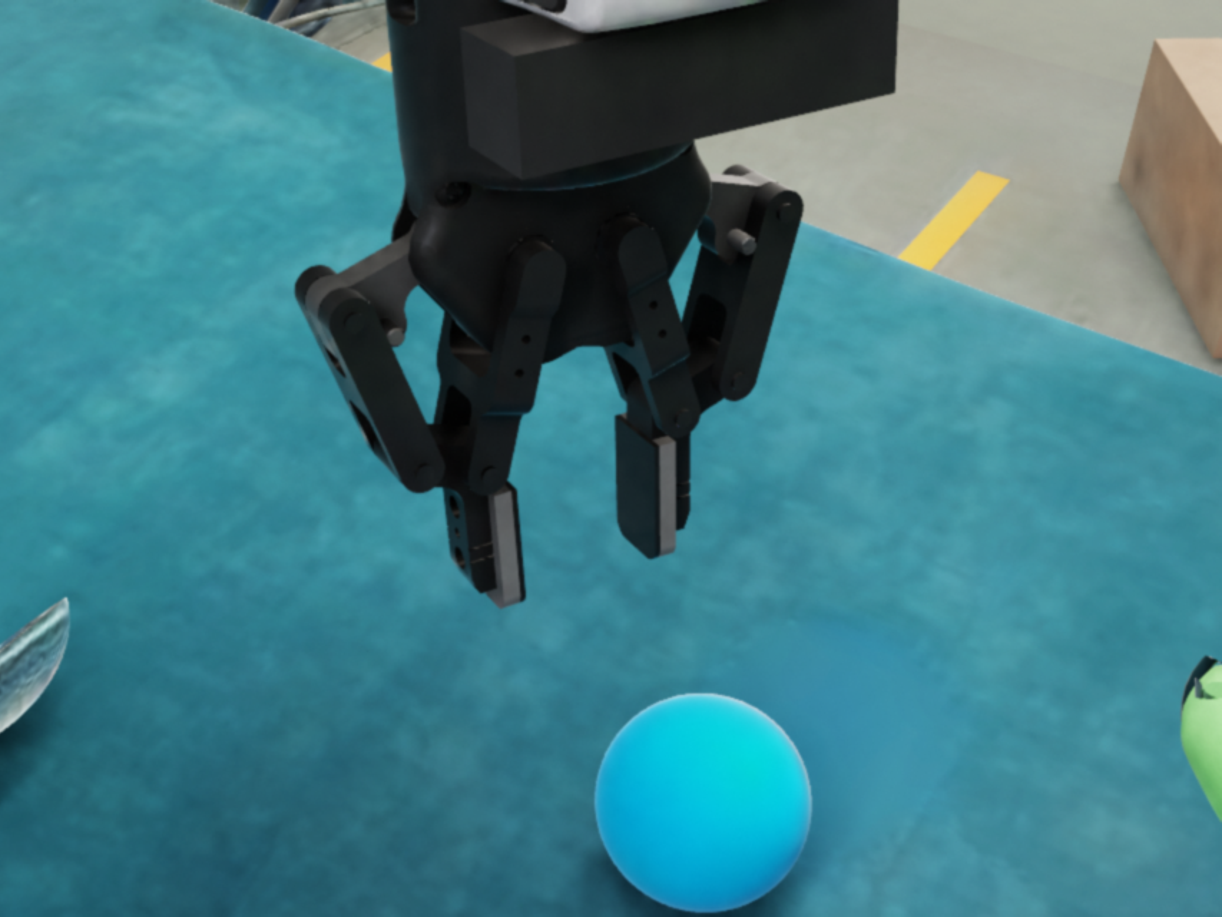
**Question:** is the blue ball at (721, 780) thinner than 45 mm across
True or false?
**Answer:** false

**Question:** At what distance from the camera does the blue ball at (721, 780) appear? Tell me briefly.
**Answer:** Looking through the camera, the blue ball at (721, 780) is about 498 mm away.

